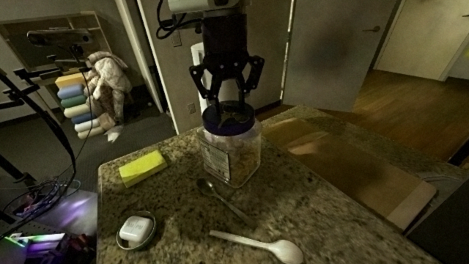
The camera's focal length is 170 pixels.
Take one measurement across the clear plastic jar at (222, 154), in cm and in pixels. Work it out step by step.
True size ≈ 14.2 cm
Endpoints: (202, 156), (259, 152)
Size in the image = √((259 − 202)² + (156 − 152)²) = 57 px
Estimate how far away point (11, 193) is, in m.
0.79
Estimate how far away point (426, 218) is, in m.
0.32
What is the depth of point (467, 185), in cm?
29.5
